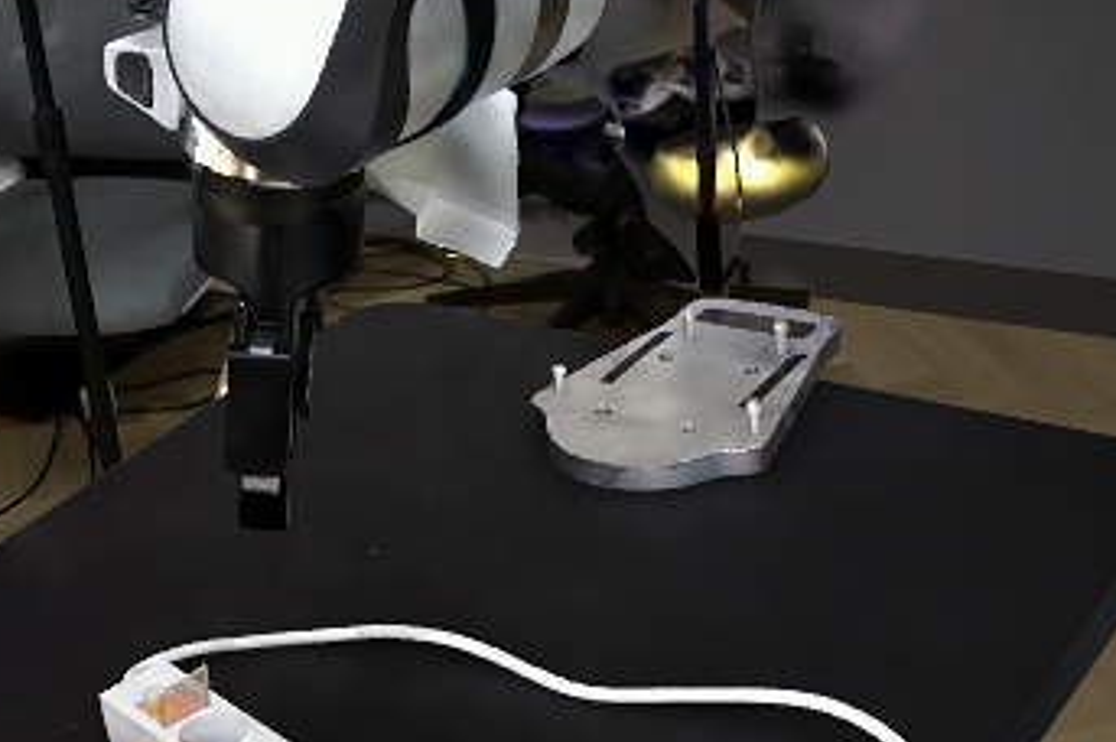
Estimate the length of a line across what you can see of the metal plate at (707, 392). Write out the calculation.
Physical span ≈ 22.2 cm
Edges: (534, 423), (822, 368)
Span in pixels = √((822 - 534)² + (423 - 368)²) = 293 px
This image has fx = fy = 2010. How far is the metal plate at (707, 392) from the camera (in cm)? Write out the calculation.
Depth = focal length × physical span / span in pixels = 2010 × 22.2 / 293 = 152.3 cm
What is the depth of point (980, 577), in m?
1.25
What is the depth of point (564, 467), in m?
1.43
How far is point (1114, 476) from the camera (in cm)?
134.1
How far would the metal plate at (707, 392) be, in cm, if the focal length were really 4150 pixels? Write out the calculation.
Depth = focal length × physical span / span in pixels = 4150 × 22.2 / 293 = 314.4 cm
